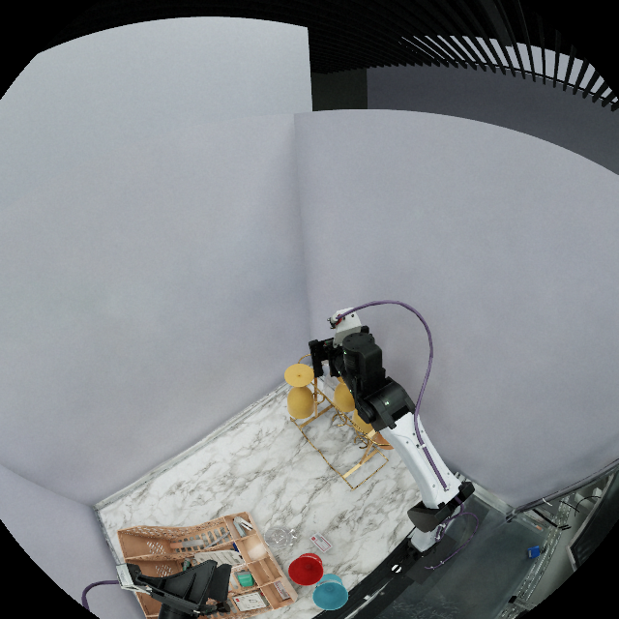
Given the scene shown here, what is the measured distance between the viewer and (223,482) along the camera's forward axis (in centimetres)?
70.5

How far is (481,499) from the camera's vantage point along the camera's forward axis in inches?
22.28

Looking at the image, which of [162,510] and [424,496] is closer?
[424,496]

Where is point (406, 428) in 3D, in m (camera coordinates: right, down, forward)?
(0.160, 0.196, 0.371)

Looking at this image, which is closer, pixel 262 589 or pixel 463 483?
pixel 463 483

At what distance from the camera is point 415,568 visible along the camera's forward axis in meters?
0.439

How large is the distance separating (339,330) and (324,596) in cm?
71.9

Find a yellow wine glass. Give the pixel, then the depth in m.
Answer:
(298, 406), 0.681 m

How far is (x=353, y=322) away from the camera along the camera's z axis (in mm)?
513

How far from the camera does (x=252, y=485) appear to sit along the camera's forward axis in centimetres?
70.2

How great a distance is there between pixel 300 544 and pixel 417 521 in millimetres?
436

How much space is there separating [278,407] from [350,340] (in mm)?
617

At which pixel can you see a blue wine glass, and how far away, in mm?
(323,594), 373 mm

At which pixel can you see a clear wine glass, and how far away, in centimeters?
(275, 540), 49.6 centimeters

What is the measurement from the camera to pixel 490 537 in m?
0.449

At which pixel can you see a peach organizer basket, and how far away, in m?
(269, 567), 0.482 m

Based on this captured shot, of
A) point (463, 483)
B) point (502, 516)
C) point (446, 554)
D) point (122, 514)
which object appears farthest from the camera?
point (122, 514)

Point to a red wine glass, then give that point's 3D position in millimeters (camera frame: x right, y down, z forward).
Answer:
[307,566], at (-7, 703, 454)

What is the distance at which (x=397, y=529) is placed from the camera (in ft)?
1.825

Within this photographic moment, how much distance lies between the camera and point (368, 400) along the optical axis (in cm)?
40.6

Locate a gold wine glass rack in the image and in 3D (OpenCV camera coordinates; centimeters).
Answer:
(369, 435), at (13.4, 28.0, 51.3)

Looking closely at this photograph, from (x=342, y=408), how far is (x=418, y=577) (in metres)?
0.631

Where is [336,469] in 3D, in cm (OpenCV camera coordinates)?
(8.8, 53.2, 73.9)
